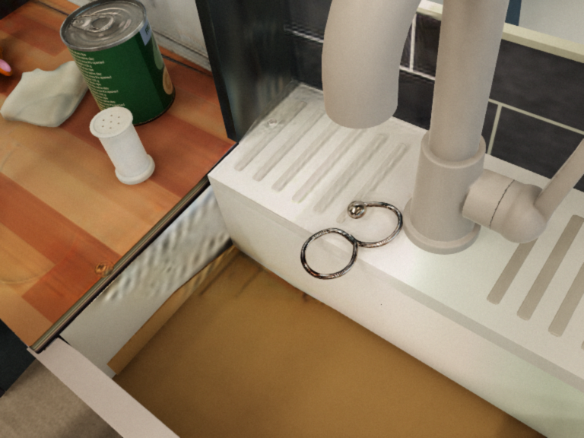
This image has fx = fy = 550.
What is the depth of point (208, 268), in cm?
46.7
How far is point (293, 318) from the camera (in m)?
0.445
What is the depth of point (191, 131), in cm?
44.1
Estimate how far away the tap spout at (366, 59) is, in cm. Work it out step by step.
Physical span ≈ 2.6 cm
Opposite edges: (322, 49), (399, 67)
Apparent span = √((399 − 322)² + (67 − 49)²) = 79 px
Depth = focal length × physical span / apparent span = 550 × 2.6 / 79 = 18.1 cm
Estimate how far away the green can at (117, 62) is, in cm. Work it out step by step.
Physical span ≈ 6.2 cm
Opposite edges: (84, 79), (157, 43)
Apparent span = √((157 − 84)² + (79 − 43)²) = 81 px
Depth = focal length × physical span / apparent span = 550 × 6.2 / 81 = 42.1 cm
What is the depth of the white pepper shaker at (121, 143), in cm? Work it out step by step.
Physical span ≈ 5.8 cm
Opposite edges: (104, 109), (141, 182)
Apparent span = √((141 − 104)² + (182 − 109)²) = 82 px
Depth = focal length × physical span / apparent span = 550 × 5.8 / 82 = 38.9 cm
